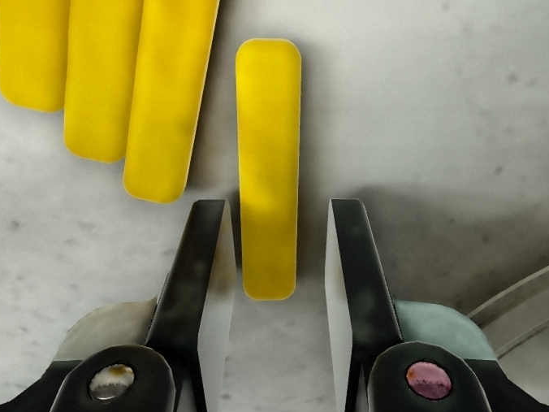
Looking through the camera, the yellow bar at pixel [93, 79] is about 7.4 cm away.
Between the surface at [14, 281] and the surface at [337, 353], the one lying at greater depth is the surface at [14, 281].
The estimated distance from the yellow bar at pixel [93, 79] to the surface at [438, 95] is 6.4 cm.
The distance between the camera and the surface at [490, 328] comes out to 8.9 cm.
